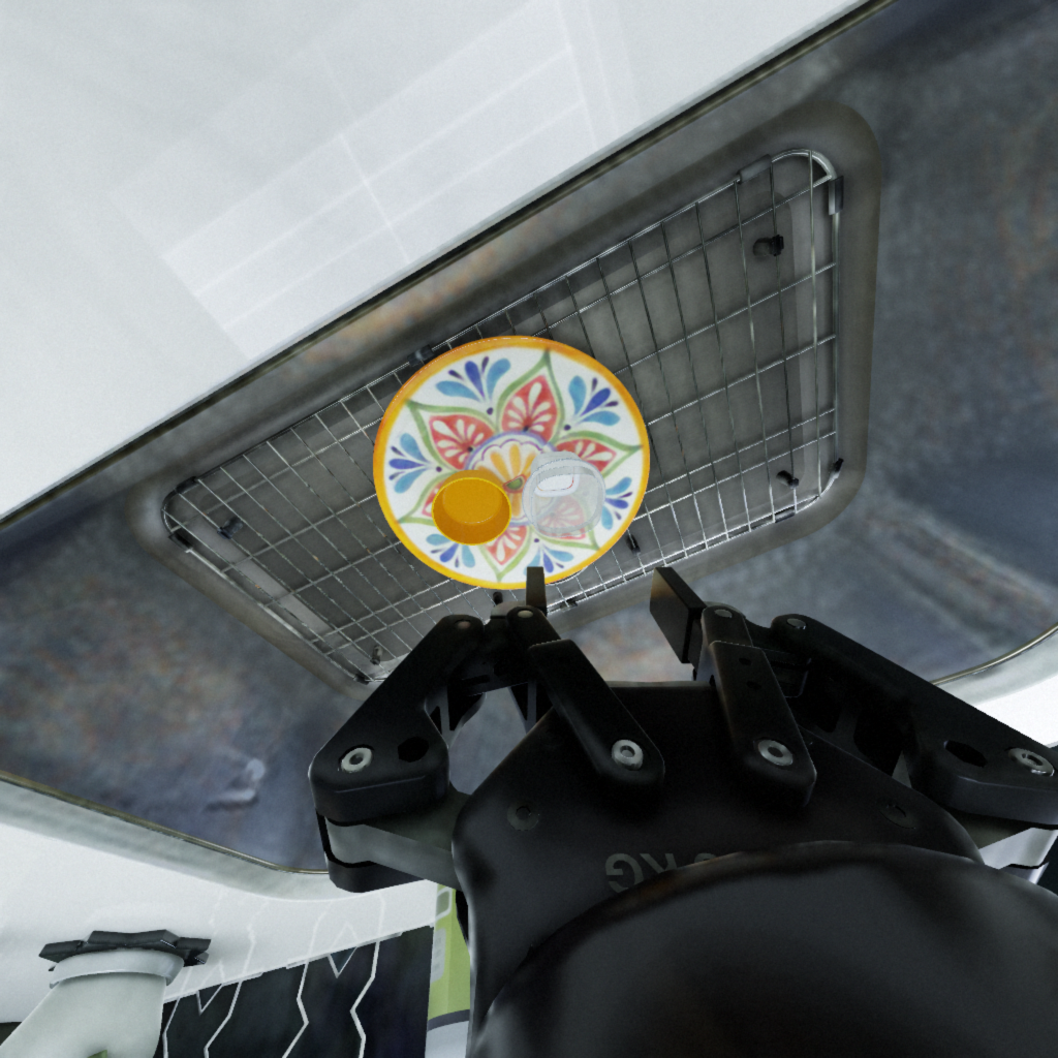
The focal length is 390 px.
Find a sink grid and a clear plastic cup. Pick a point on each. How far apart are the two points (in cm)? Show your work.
Sink grid: pixel (761, 250), depth ≈ 31.7 cm
Clear plastic cup: pixel (553, 471), depth ≈ 32.2 cm
Difference across the image ≈ 24.6 cm
Depth difference = 32.2 − 31.7 = 0.5 cm
Total distance = √(difference across the image² + depth difference²) = √(24.6² + 0.5²) = 24.6 cm
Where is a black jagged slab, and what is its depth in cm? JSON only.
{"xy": [152, 942], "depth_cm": 37.7}
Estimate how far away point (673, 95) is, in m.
0.10
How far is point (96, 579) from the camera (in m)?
0.34
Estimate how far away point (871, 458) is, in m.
0.40
